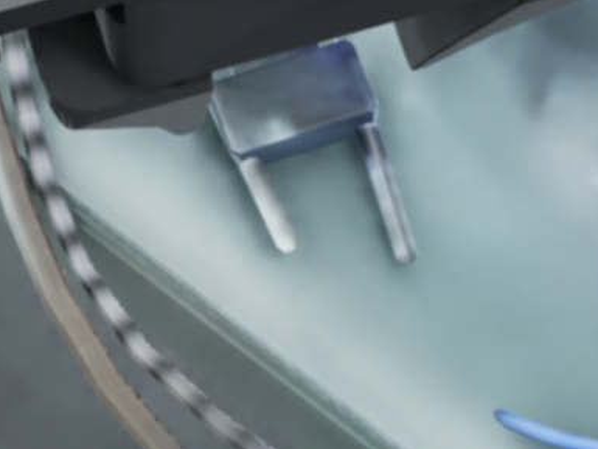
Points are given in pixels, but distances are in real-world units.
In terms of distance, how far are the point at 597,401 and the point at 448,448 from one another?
0.02m

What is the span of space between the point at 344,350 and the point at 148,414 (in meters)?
0.03

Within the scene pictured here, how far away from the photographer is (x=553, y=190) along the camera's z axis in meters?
0.48

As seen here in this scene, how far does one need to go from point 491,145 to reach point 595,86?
0.02m

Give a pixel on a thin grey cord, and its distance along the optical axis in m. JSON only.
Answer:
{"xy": [177, 389], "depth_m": 0.459}

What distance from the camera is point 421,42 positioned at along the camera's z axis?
461mm

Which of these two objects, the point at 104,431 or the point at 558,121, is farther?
the point at 104,431

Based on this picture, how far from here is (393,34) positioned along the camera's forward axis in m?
0.49

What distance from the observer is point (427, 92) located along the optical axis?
484 millimetres

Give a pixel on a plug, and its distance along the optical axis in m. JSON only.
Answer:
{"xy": [336, 92], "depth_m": 0.475}

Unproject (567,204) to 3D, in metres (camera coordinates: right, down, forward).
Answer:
(0.040, -0.003, 0.477)

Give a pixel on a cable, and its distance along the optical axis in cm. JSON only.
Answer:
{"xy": [48, 289], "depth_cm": 46.7}

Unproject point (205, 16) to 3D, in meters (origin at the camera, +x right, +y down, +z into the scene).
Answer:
(-0.011, -0.025, 0.382)

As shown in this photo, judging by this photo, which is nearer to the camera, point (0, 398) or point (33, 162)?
point (33, 162)

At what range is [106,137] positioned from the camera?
481 millimetres

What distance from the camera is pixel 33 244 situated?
1.540 ft

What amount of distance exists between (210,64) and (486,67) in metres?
0.10

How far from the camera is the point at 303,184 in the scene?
18.82 inches

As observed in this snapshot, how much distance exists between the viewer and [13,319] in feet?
4.20
